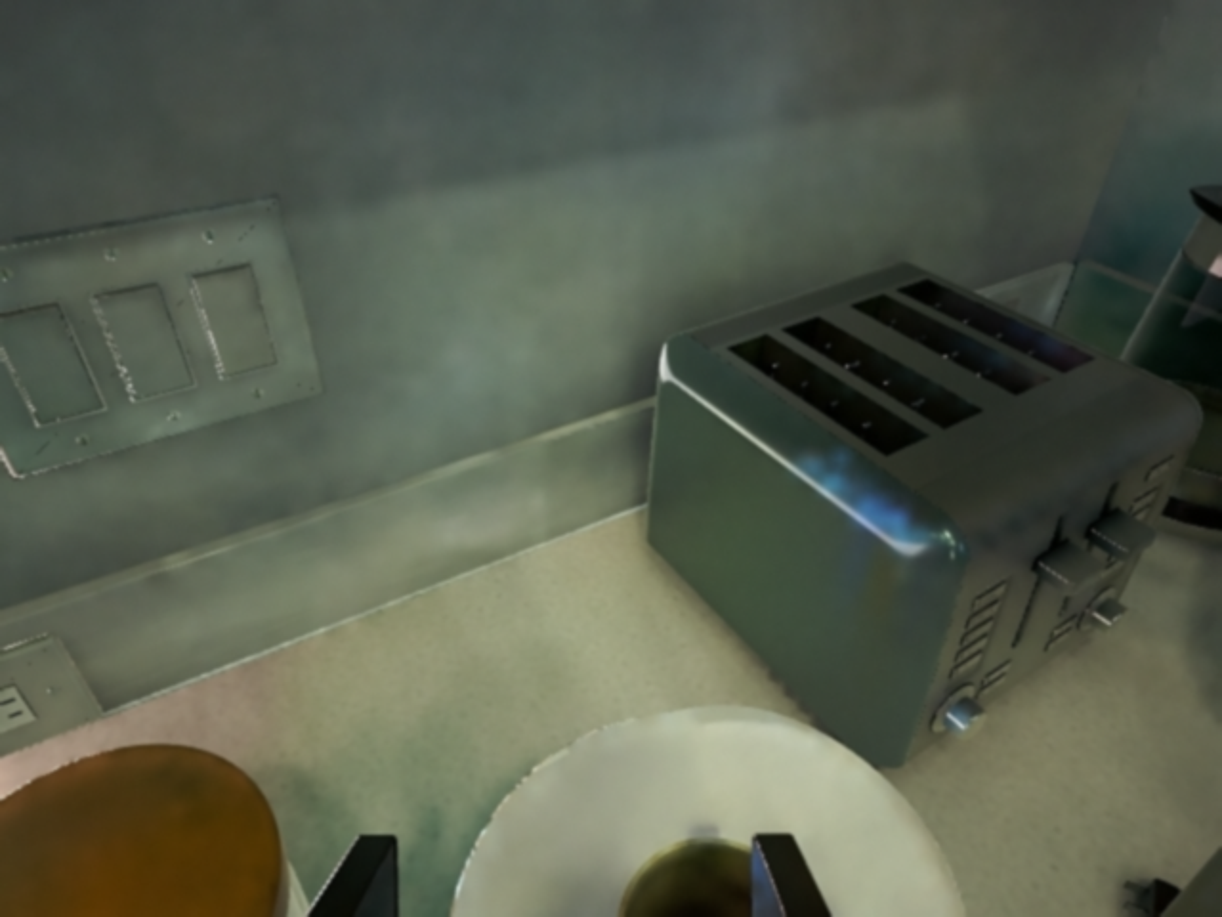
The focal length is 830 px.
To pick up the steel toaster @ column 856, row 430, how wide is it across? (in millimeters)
344 mm
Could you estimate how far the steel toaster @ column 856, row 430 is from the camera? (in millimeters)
513 mm
